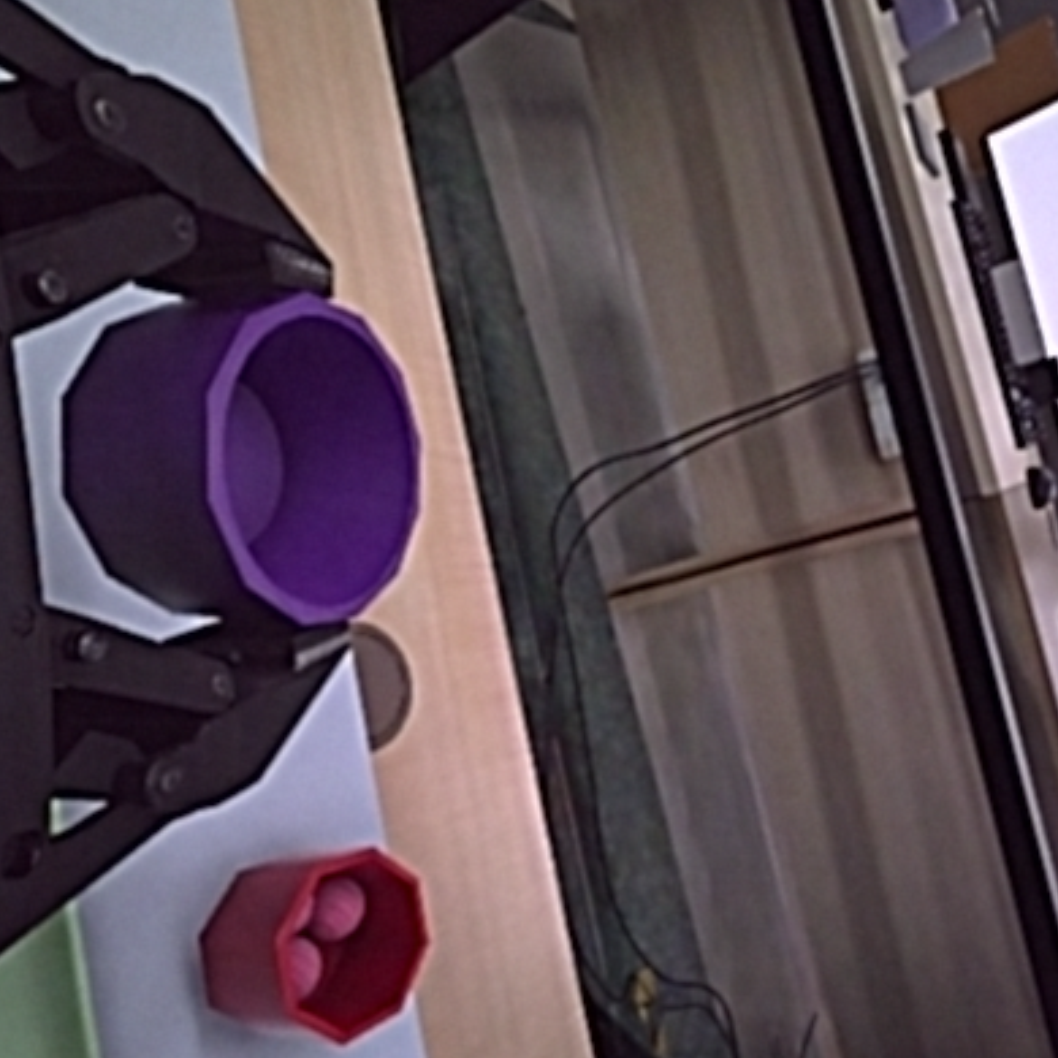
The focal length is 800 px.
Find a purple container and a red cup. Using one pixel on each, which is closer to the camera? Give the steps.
Purple container: at (242, 478), depth ~ 16.1 cm
Red cup: at (348, 986), depth ~ 24.3 cm
Comparison: 16.1 < 24.3
Answer: purple container
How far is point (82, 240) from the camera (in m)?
0.088
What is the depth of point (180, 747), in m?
0.106
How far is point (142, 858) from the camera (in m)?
0.219
